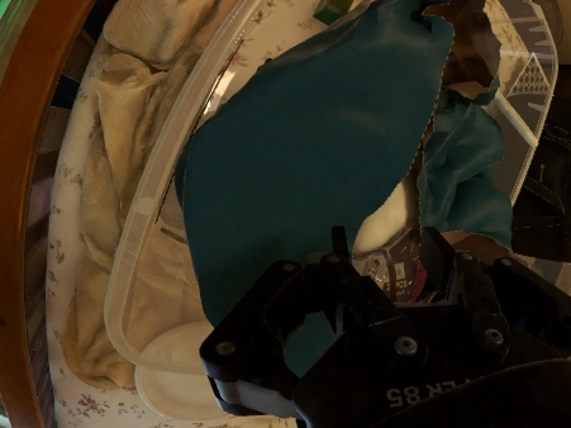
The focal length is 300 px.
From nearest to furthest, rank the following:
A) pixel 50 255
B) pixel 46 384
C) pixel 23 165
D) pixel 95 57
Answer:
1. pixel 23 165
2. pixel 95 57
3. pixel 50 255
4. pixel 46 384

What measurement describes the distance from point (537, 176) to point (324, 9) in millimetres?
620

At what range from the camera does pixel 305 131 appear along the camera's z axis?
16.8cm

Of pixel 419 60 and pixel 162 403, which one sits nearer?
pixel 419 60

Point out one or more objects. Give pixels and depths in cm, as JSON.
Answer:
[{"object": "small green carton", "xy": [336, 8], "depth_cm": 36.9}]

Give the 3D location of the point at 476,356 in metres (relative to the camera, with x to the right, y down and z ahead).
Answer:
(0.049, 0.037, 0.061)

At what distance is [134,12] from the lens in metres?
0.277

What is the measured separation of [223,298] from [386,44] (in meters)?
0.196

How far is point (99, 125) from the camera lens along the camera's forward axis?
13.48 inches

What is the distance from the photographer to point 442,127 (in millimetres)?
187

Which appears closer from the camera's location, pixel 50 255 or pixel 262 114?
pixel 262 114

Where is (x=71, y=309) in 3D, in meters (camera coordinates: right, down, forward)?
(-0.318, 0.127, 0.350)

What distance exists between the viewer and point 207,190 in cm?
19.3

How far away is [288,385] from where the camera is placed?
2.81 inches

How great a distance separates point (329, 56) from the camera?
14.1 centimetres

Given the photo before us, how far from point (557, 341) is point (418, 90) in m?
0.147

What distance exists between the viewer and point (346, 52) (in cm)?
13.9

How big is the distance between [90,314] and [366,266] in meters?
0.396
